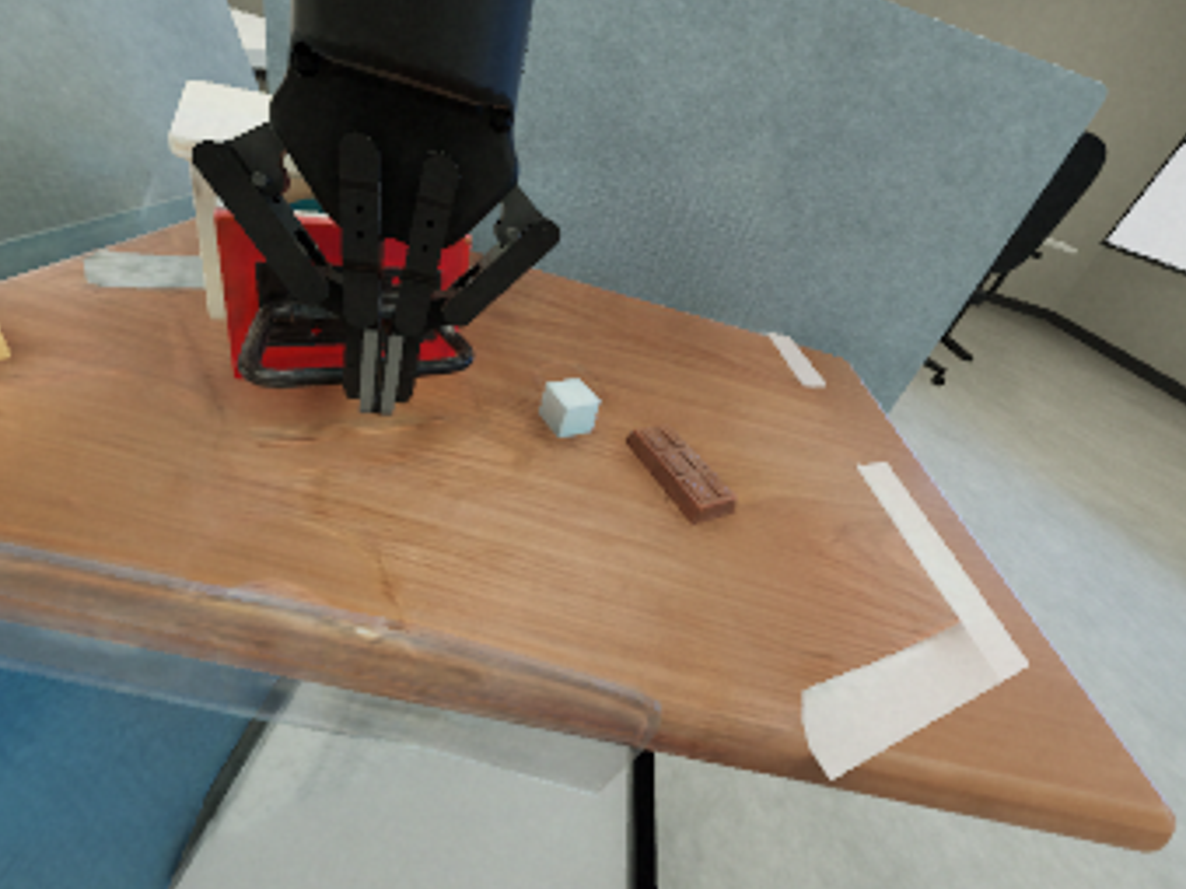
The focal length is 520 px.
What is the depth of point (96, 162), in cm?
40.5
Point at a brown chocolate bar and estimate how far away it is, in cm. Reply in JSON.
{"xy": [680, 484], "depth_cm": 27.6}
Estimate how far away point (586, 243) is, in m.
0.506
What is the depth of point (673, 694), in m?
0.191
